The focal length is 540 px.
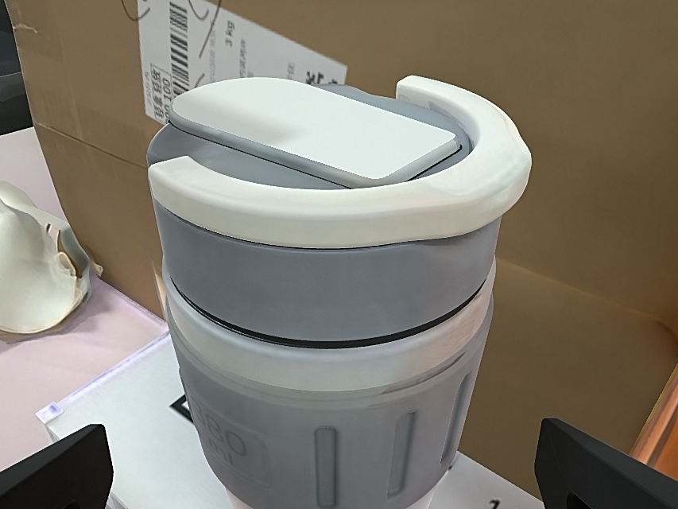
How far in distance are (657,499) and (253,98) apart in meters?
0.111

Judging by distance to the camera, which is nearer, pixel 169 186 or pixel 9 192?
pixel 169 186

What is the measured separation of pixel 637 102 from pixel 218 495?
189 mm

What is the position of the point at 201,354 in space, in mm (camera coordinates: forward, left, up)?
(112, 29, -21)

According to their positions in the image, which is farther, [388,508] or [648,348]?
[648,348]

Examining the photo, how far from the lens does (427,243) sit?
91mm

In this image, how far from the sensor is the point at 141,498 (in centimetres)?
19.9

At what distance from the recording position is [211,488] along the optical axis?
203 millimetres

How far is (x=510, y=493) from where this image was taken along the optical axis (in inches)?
7.95

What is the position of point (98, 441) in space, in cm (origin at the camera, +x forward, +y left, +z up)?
(10.5, 4.7, -3.7)

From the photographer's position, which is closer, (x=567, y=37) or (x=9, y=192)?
(x=567, y=37)

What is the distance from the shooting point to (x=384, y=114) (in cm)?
12.0

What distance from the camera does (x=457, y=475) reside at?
0.681 feet

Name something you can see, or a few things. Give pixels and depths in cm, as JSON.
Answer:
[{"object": "cream cloth", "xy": [19, 258], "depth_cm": 42.1}]

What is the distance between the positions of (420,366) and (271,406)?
3.1 cm

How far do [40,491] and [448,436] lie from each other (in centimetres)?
9.1

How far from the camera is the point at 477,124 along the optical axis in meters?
0.113

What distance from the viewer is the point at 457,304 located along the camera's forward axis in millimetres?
105
